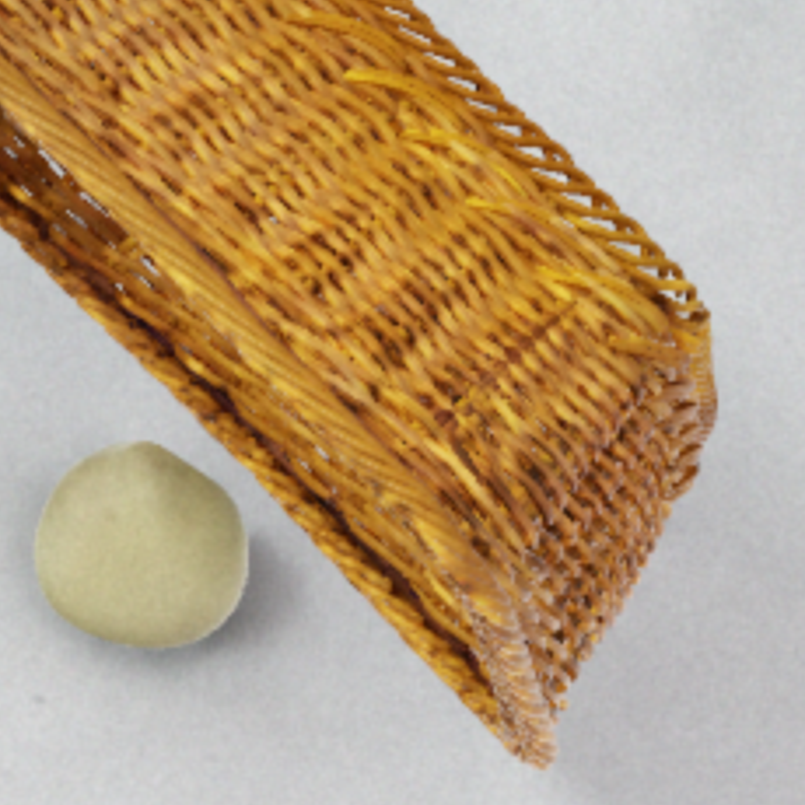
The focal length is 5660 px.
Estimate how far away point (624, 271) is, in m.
1.407
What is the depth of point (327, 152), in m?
1.401
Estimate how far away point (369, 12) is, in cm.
142.7
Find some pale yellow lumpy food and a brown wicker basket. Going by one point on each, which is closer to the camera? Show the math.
Pale yellow lumpy food: pixel (110, 530), depth ≈ 157.5 cm
Brown wicker basket: pixel (218, 124), depth ≈ 140.4 cm
Compare the depths: 140.4 < 157.5
Closer to the camera: brown wicker basket
